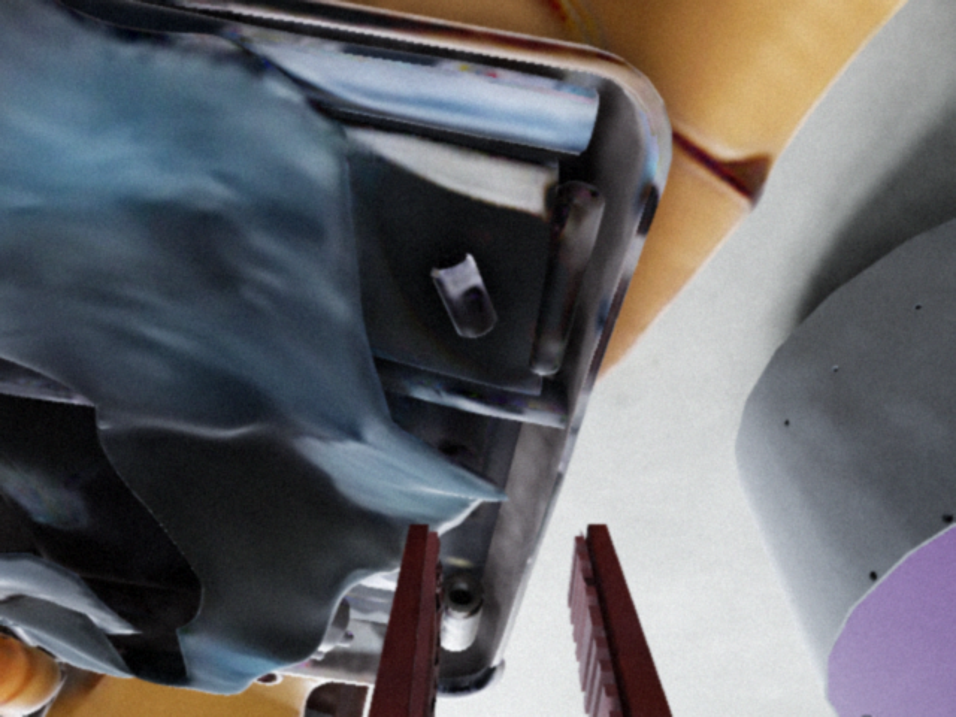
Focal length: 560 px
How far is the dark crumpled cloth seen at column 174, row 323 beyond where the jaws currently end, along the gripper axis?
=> About 7.0 centimetres along the axis.
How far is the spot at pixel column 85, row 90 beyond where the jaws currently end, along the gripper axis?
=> About 3.9 centimetres along the axis.
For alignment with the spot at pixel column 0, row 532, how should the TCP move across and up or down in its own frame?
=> Shift 24.2 centimetres to the left and 11.4 centimetres down.
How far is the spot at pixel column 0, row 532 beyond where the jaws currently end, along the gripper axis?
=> About 11.5 centimetres along the axis.
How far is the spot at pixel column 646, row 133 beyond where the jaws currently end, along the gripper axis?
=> About 6.4 centimetres along the axis.
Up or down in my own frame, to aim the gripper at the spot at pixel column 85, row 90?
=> Shift up.
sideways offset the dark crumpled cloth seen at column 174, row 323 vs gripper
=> 9.8 centimetres to the left, roughly.
